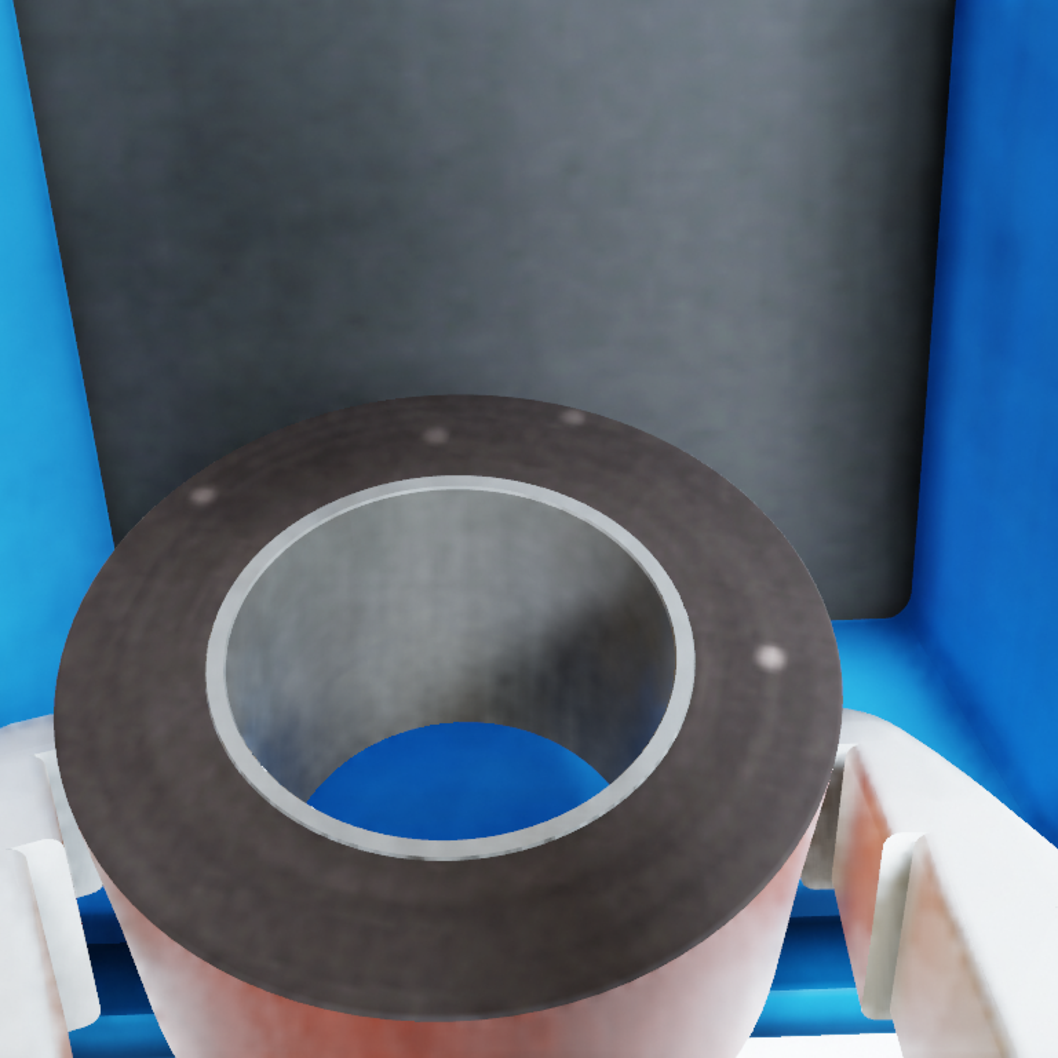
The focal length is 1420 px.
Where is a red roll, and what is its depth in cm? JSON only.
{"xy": [726, 770], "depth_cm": 7.5}
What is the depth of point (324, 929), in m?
0.07
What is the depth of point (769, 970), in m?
0.09
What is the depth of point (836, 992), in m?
0.12
